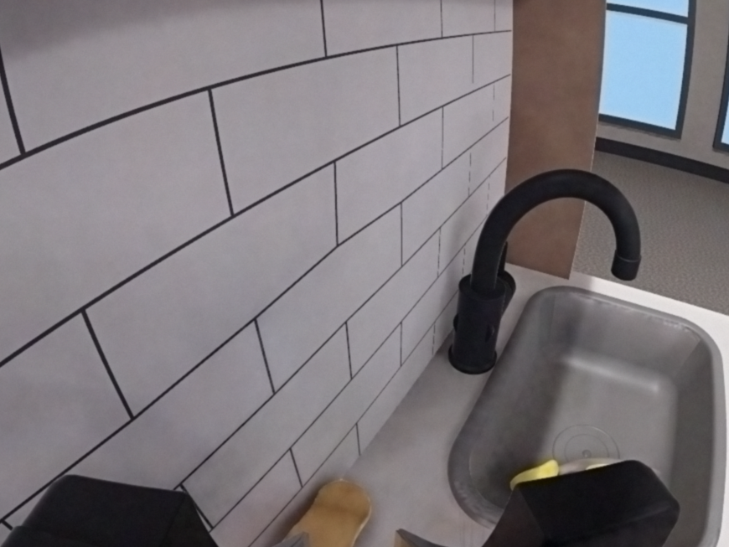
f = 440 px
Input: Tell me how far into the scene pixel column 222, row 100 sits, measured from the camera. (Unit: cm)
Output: 10.4 cm.
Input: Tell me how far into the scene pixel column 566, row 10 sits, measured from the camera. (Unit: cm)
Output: 27.5 cm.
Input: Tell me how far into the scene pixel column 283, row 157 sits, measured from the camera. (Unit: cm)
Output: 13.1 cm.
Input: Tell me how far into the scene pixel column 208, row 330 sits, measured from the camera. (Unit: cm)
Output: 12.3 cm.
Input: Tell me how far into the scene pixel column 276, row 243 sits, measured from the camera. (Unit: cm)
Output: 13.9 cm.
